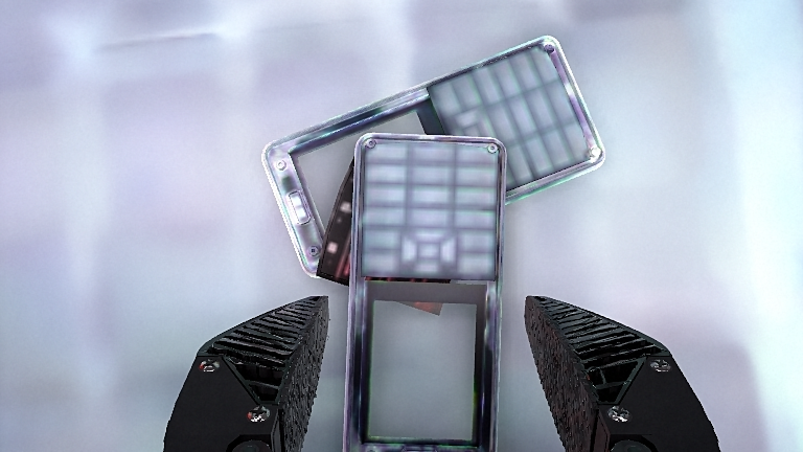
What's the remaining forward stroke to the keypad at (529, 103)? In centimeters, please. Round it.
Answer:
6 cm.
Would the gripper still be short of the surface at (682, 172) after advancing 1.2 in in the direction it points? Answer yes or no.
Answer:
Yes.
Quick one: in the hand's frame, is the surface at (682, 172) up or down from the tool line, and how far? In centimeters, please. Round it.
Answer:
3 cm up.
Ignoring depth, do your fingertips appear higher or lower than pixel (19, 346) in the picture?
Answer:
Higher.
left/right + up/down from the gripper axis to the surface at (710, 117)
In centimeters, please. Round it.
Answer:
11 cm to the right and 5 cm up.
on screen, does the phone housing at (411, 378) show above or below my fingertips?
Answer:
Below.
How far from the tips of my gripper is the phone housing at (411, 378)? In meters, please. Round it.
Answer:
0.04 m.
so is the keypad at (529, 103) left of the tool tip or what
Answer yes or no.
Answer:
No.
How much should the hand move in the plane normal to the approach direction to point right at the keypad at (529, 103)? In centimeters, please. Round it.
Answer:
4 cm to the right and 5 cm up.
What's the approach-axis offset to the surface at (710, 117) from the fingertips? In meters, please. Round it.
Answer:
0.06 m.
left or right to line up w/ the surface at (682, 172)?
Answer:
Right.
